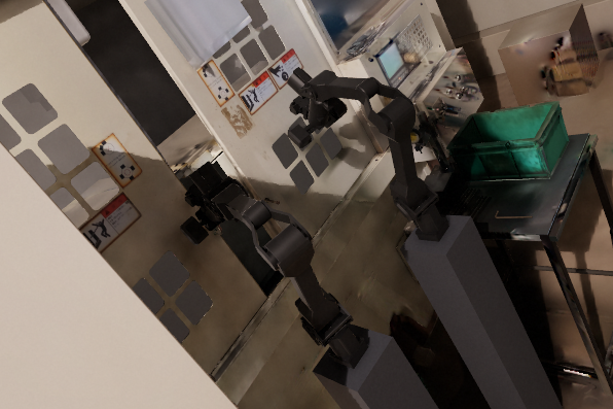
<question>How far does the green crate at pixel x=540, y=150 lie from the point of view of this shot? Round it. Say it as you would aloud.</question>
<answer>one hundred thirty-eight centimetres</answer>
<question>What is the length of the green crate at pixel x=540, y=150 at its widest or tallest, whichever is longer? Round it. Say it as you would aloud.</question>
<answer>thirty-six centimetres</answer>
